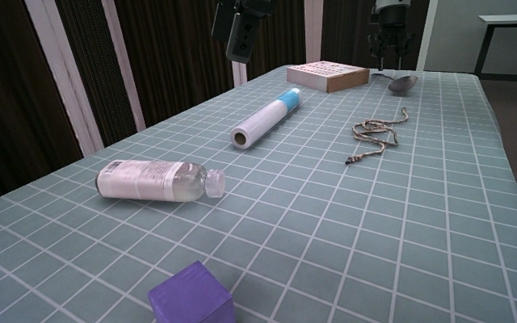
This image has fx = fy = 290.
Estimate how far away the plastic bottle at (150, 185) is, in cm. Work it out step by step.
Real span ≈ 6.1 cm
Endpoints: (150, 200), (151, 160)
Span in the image = √((151 - 150)² + (200 - 160)²) = 40 px
Distance = focal length · real span / span in the image = 290 · 6.1 / 40 = 44.2 cm
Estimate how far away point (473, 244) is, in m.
0.328
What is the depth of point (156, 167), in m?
0.426
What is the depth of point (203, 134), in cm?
64.6
